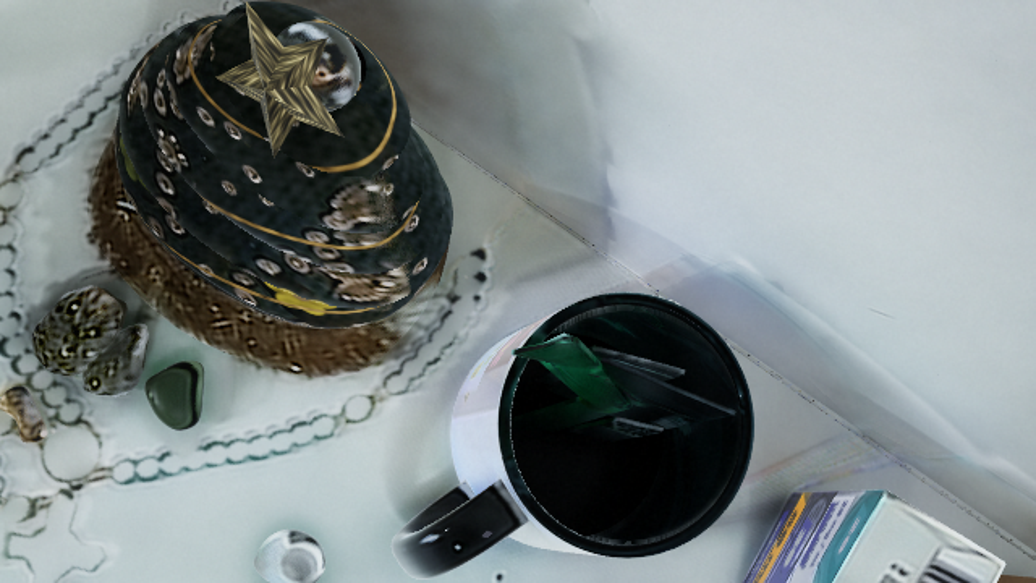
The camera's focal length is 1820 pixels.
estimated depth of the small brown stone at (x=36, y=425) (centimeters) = 61.8
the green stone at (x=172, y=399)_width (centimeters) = 2.0
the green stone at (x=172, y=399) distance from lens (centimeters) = 62.2
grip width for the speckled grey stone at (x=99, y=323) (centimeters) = 3.7
